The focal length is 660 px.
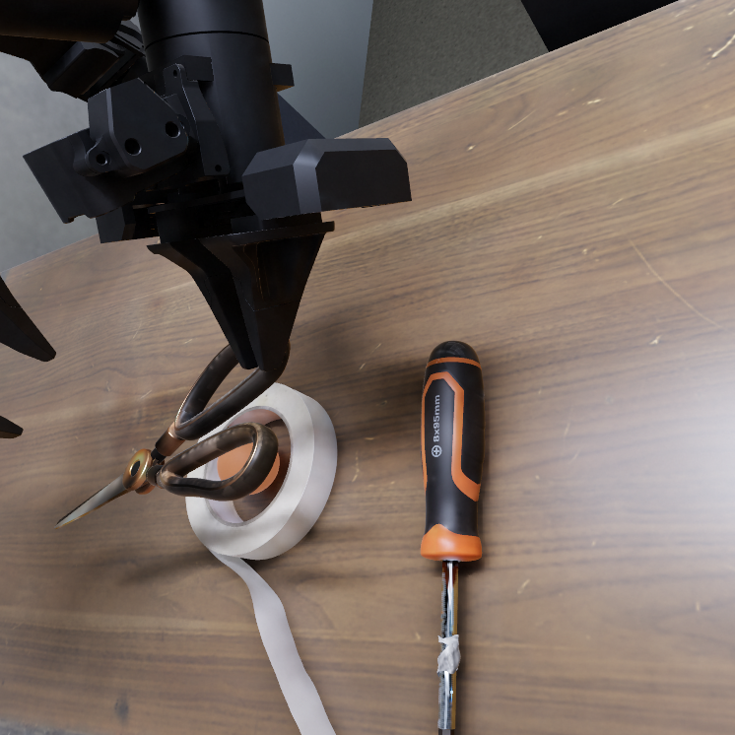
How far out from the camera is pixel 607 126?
1.329 ft

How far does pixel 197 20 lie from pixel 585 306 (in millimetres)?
248

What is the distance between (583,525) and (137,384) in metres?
0.42

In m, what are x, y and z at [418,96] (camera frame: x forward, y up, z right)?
(1.883, 0.799, 0.149)

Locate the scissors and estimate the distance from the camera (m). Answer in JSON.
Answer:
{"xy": [265, 448], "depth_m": 0.314}

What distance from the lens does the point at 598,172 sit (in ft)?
1.30

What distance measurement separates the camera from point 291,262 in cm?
32.5

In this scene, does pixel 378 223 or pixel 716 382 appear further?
pixel 378 223

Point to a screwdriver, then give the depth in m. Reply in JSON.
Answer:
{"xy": [453, 432], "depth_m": 0.359}

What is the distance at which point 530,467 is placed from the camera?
36.1 cm

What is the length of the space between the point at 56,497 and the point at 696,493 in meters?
0.54

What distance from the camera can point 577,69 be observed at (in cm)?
43.6

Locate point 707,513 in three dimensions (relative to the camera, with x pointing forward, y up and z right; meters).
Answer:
(0.301, -0.067, 0.157)

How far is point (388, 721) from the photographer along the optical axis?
36.3cm

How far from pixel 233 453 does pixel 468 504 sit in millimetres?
169

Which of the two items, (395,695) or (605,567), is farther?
(395,695)

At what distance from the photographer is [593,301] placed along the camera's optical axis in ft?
1.22

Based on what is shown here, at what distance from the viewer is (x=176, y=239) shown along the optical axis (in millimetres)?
332
